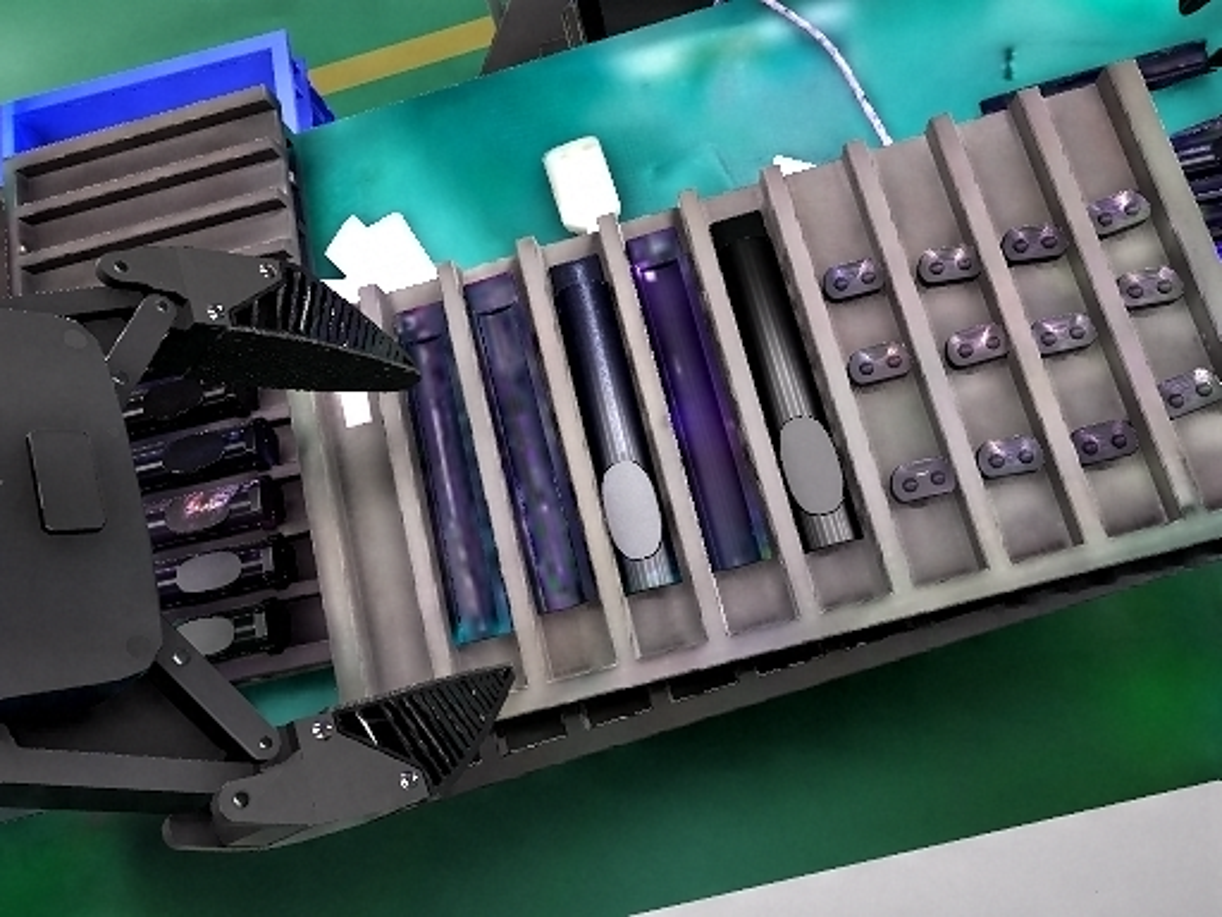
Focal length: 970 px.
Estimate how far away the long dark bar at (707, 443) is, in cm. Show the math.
True size ≈ 12.9 cm
Endpoints: (649, 234), (742, 565)
Size in pixels = √((742 - 649)² + (565 - 234)²) = 344 px
Distance = focal length × true size / size in pixels = 970 × 12.9 / 344 = 36.4 cm
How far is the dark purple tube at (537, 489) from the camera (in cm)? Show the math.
True size ≈ 12.9 cm
Endpoints: (485, 279), (567, 608)
Size in pixels = √((567 - 485)² + (608 - 279)²) = 339 px
Distance = focal length × true size / size in pixels = 970 × 12.9 / 339 = 36.9 cm
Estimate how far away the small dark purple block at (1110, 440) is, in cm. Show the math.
True size ≈ 2.0 cm
Endpoints: (1076, 449), (1135, 434)
Size in pixels = √((1135 - 1076)² + (449 - 434)²) = 61 px
Distance = focal length × true size / size in pixels = 970 × 2.0 / 61 = 31.8 cm
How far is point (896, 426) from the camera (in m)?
0.35
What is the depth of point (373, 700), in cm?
23.0
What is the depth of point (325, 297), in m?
0.28
